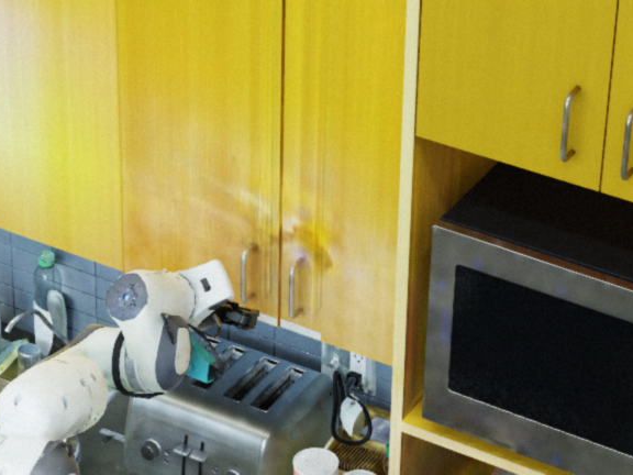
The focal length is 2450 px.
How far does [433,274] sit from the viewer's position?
11.529 ft

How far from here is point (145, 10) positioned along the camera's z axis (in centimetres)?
381.2

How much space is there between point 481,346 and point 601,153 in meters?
0.40

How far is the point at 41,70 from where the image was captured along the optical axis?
399.3cm

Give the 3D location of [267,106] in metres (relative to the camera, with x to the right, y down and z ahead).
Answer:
(-0.075, -0.202, 3.775)

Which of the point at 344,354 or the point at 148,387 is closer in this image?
the point at 148,387

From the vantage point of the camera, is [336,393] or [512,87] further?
[336,393]

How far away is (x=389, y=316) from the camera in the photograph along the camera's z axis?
3855 mm

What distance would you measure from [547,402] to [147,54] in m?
0.86

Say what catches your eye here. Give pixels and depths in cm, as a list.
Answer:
- yellow green sponge (0, 362): 459.2 cm

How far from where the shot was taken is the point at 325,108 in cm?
372.3

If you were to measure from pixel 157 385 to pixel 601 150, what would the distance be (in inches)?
29.83

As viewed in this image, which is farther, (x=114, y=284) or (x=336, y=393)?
(x=336, y=393)

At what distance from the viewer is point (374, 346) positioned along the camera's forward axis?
390.3 centimetres

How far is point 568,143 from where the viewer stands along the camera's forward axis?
10.790 ft

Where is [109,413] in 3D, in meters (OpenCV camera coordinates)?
(-0.385, 0.328, 4.554)

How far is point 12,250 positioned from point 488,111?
1.58 m

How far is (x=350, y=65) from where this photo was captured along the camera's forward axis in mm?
3660
